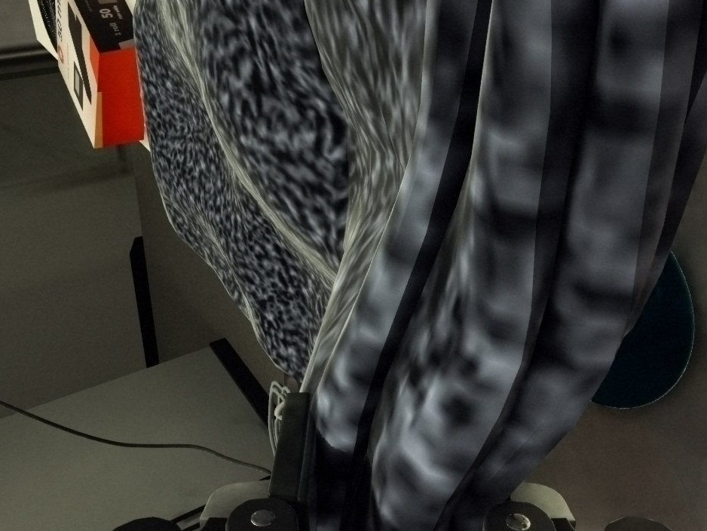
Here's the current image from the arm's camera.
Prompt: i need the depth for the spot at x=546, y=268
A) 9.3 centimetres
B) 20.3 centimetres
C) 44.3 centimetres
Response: A

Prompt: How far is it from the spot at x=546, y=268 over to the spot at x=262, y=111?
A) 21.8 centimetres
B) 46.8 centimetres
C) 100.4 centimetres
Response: A

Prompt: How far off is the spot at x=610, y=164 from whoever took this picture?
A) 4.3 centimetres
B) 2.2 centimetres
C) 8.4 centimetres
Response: C

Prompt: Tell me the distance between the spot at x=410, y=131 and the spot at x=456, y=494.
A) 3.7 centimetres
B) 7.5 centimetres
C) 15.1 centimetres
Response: B

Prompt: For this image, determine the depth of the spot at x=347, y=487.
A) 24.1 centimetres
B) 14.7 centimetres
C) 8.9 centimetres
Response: B

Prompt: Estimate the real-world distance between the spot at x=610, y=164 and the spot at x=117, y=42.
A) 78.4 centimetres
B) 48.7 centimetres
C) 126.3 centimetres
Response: A

